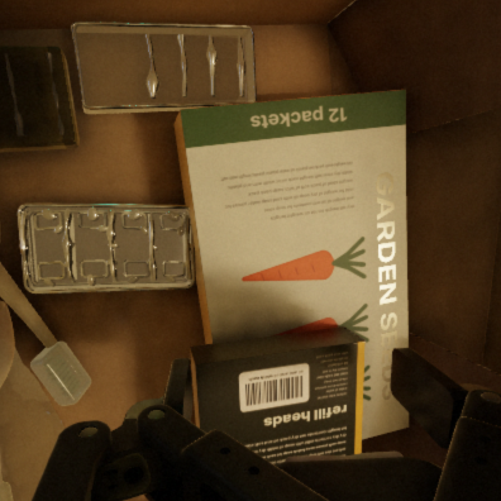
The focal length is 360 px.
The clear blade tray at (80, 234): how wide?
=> 4.3 cm wide.
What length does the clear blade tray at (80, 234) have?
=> Somewhere around 8.0 cm.
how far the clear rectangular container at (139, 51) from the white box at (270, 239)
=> Approximately 10.7 cm.
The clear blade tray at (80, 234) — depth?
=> Maybe 17.0 cm.
